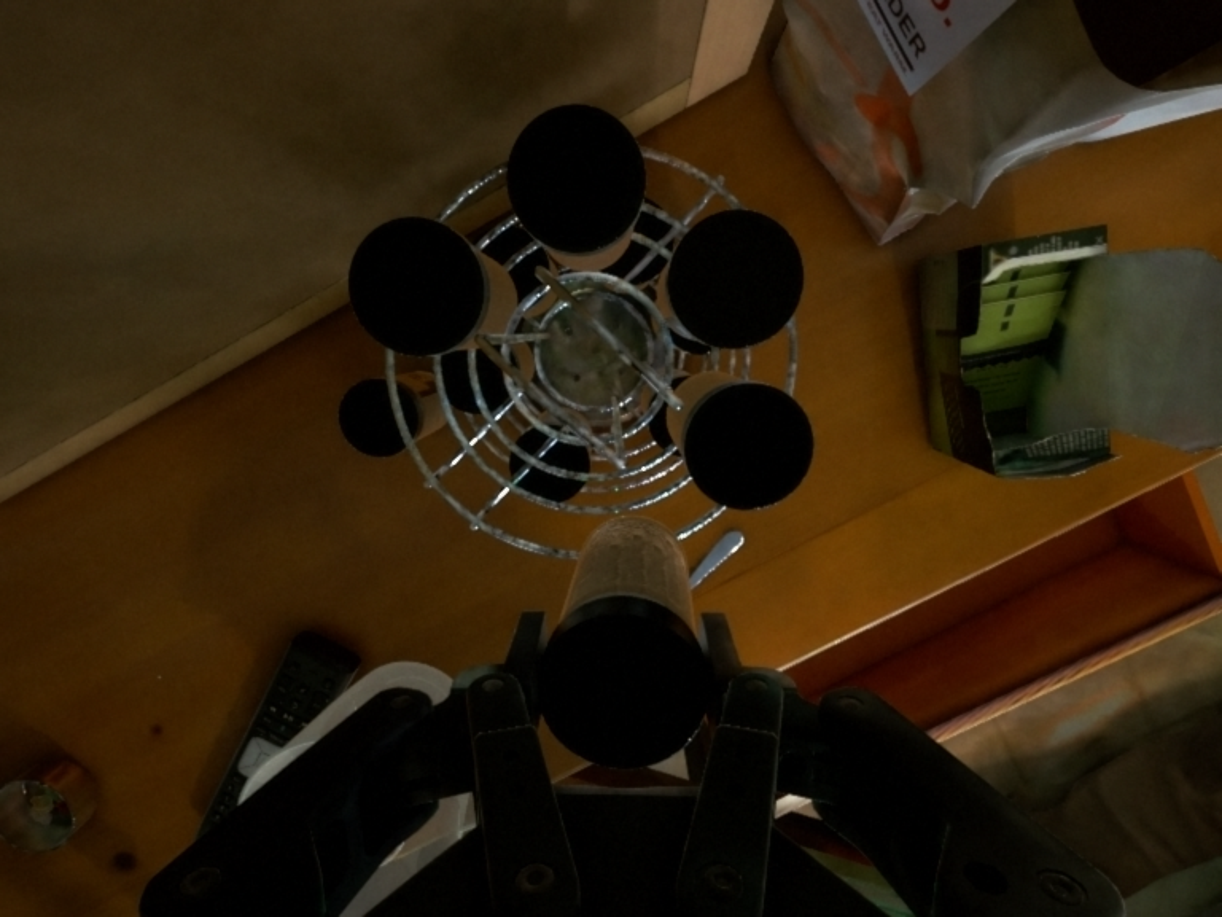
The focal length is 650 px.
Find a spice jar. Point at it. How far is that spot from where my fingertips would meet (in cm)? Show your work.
Where the fingertips would meet: pixel (622, 638), depth: about 19.1 cm
Spice jar: pixel (422, 277), depth: about 21.4 cm
Forward = object depth - fingertip depth = 21.4 - 19.1 = 2.3 cm
Right of the fingertips: about -6.5 cm
Down from the fingertips: about -11.2 cm
Distance = sqrt(forward^2 + right^2 + down^2) = sqrt(2.3^2 + (-6.5)^2 + (-11.2)^2) = 13.2 cm
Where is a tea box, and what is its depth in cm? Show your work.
Pixel: (1105, 371)
Edge pixels: (1067, 230), (1083, 472)
Span in the image = sqrt((1083 - 1067)^2 + (472 - 230)^2) = 243 px
True span: about 13.7 cm
Distance = focal length * true span / span in the image = 650 * 13.7 / 243 = 36.6 cm
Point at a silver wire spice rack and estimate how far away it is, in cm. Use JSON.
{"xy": [584, 354], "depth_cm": 44.0}
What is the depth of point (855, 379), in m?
0.454
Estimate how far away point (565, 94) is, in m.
0.318
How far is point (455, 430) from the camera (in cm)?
31.6
